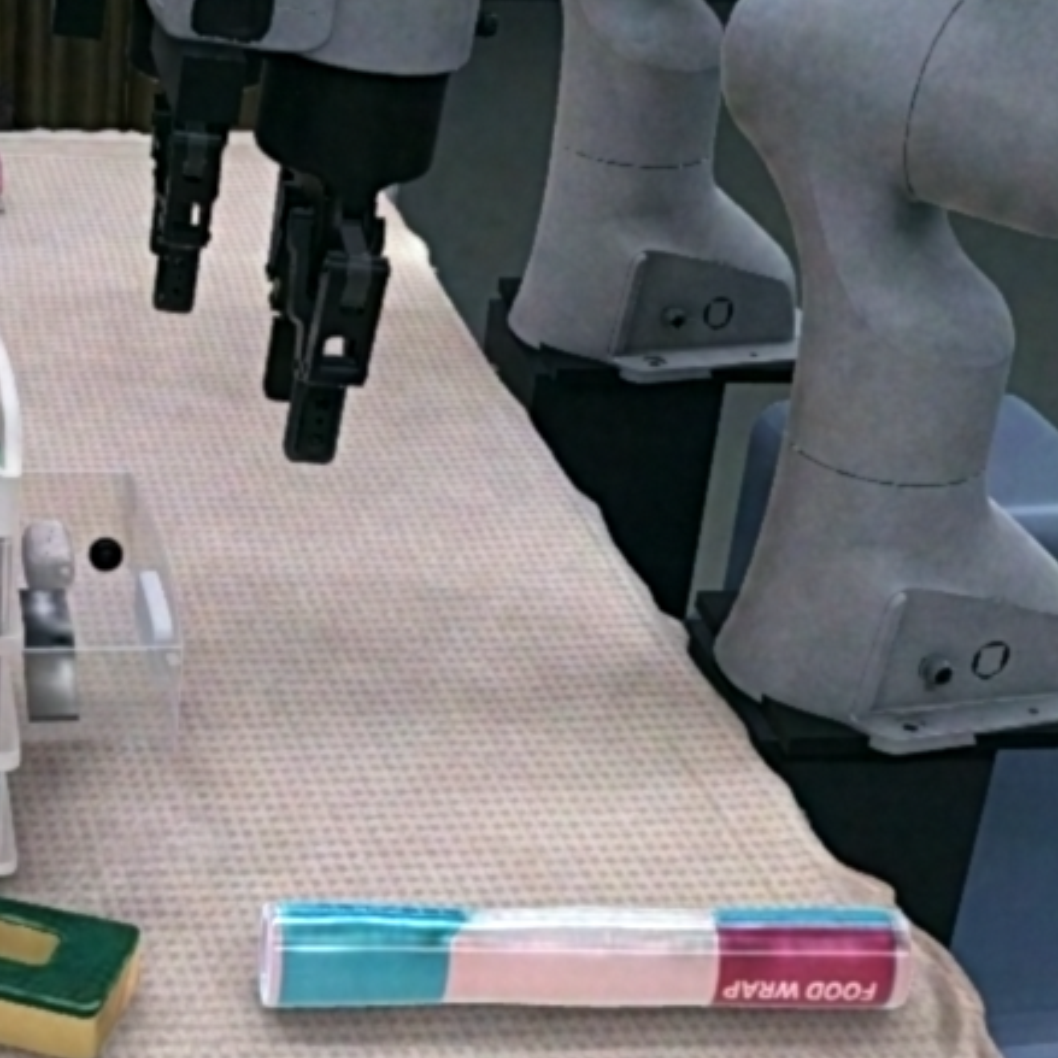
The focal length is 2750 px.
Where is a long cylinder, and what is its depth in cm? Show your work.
Position in the image: (333, 948)
Opposite edges: (258, 954), (913, 954)
Size in pixels = 913 − 258 = 655 px
Physical size ≈ 30.0 cm
Depth = focal length × physical size / size in pixels = 2750 × 30.0 / 655 = 126.0 cm
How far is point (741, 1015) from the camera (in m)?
1.268
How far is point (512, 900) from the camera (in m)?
1.337
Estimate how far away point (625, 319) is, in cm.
189.9
